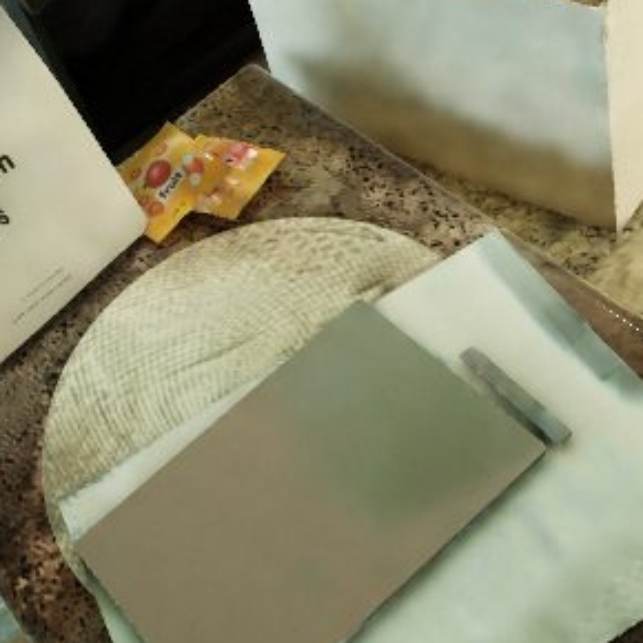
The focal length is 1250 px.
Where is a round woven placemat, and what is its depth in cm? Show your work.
Location: (114, 380)
Opposite edges: (46, 503), (341, 219)
Apparent size = √((341 - 46)² + (503 - 219)²) = 409 px
Real size ≈ 34.3 cm
Depth = focal length · real size / apparent size = 1250 · 34.3 / 409 = 104.8 cm
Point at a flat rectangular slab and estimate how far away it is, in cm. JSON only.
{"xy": [369, 409], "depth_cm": 93.3}
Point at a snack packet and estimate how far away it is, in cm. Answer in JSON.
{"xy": [171, 158], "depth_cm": 115.2}
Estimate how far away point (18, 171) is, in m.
1.040
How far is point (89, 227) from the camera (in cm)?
110.2
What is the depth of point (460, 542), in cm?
85.5
